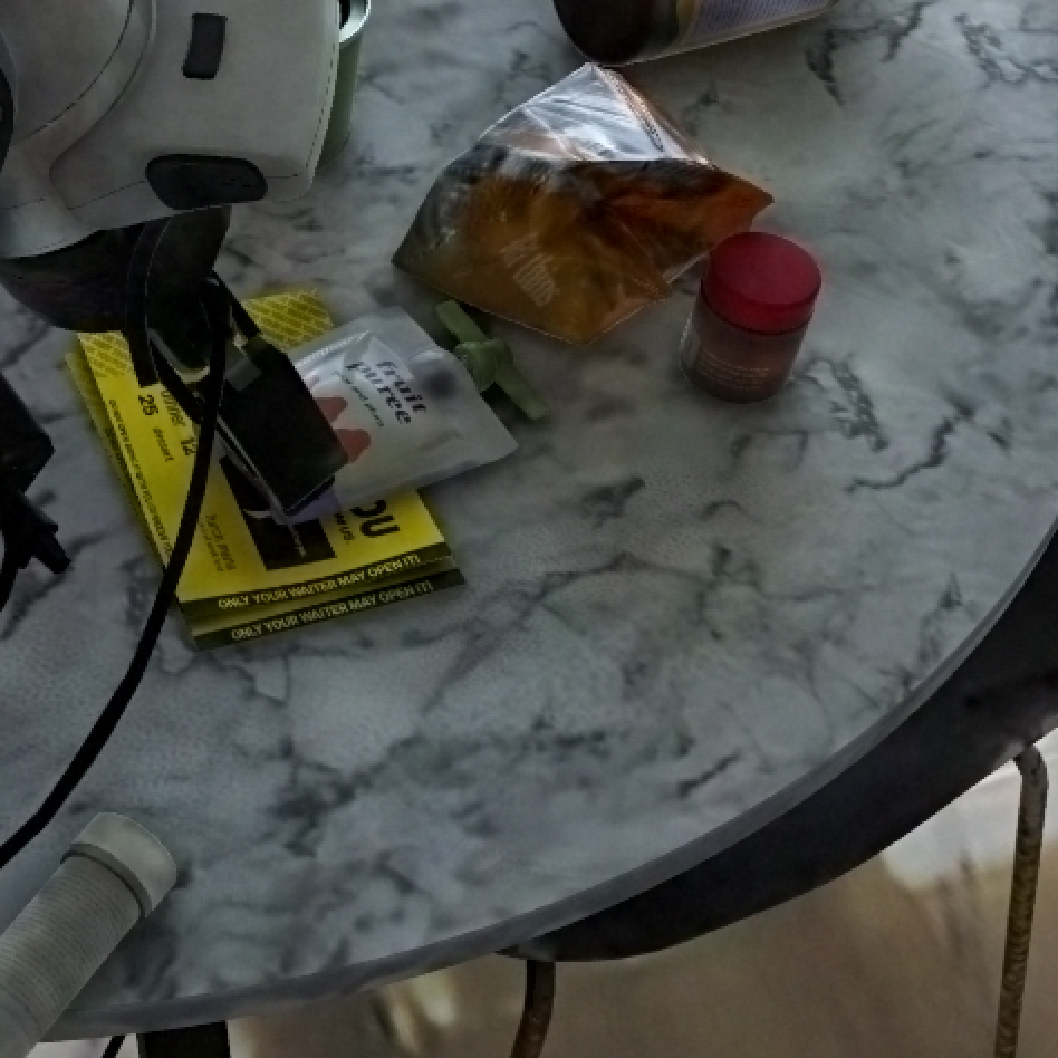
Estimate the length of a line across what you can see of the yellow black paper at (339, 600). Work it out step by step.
Actual span ≈ 10.3 cm
Edges: (190, 631), (463, 576)
Apparent span = √((463 - 190)² + (631 - 576)²) = 278 px
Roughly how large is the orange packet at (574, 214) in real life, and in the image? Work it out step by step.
Actual span ≈ 10.4 cm
Edges: (476, 307), (671, 125)
Apparent span = √((671 - 476)² + (307 - 125)²) = 267 px
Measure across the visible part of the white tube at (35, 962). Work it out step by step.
Actual span ≈ 2.9 cm
Edges: (1, 935), (75, 995)
Apparent span = √((75 - 1)² + (995 - 935)²) = 95 px
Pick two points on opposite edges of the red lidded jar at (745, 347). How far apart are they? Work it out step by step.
Actual span ≈ 4.5 cm
Edges: (685, 327), (794, 363)
Apparent span = √((794 - 685)² + (363 - 327)²) = 115 px
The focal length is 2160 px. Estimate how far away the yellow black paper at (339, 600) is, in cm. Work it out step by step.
Distance = focal length · actual span / apparent span = 2160 · 10.3 / 278 = 80.0 cm
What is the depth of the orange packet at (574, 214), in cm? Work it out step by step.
Distance = focal length · actual span / apparent span = 2160 · 10.4 / 267 = 84.1 cm
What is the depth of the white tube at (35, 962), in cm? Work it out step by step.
Distance = focal length · actual span / apparent span = 2160 · 2.9 / 95 = 65.9 cm
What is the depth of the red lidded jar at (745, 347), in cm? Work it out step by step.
Distance = focal length · actual span / apparent span = 2160 · 4.5 / 115 = 84.5 cm
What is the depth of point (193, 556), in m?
0.78
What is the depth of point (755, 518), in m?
0.82
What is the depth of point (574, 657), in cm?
77.1
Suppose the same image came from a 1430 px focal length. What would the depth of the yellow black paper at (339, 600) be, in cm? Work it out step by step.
Distance = focal length · actual span / apparent span = 1430 · 10.3 / 278 = 53.0 cm
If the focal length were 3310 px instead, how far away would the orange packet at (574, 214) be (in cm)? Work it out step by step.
Distance = focal length · actual span / apparent span = 3310 · 10.4 / 267 = 128.9 cm
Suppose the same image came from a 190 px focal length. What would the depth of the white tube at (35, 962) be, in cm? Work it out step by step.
Distance = focal length · actual span / apparent span = 190 · 2.9 / 95 = 5.8 cm
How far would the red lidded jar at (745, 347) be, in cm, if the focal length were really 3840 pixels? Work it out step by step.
Distance = focal length · actual span / apparent span = 3840 · 4.5 / 115 = 150.3 cm
